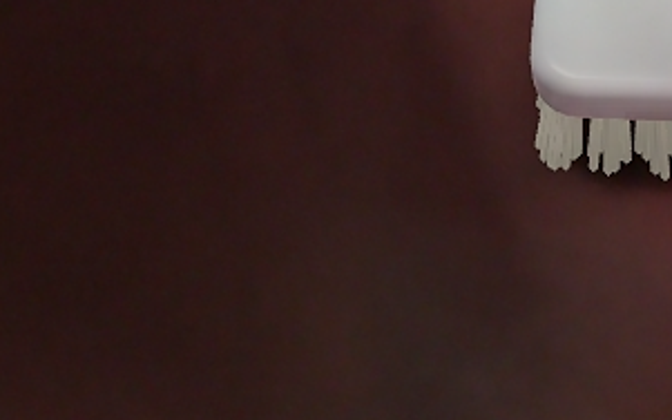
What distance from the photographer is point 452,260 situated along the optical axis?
0.114 meters

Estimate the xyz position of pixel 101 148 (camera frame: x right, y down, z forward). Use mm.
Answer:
(-35, -10, 137)

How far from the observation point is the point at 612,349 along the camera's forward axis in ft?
0.342

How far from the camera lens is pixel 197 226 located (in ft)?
0.418

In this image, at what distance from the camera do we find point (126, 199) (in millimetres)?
133

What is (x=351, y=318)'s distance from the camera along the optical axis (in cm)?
11.6

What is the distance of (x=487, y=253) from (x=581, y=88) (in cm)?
2.9

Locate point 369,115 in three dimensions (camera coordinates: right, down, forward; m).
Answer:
(0.005, -0.014, 0.126)

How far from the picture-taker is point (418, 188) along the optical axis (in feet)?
0.392

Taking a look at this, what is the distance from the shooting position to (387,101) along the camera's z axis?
0.414ft

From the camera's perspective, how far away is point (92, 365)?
0.408 feet

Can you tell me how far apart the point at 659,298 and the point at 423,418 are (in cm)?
3.4

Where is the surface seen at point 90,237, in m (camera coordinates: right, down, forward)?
(-0.035, 0.004, 0.132)

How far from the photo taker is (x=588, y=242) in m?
0.110
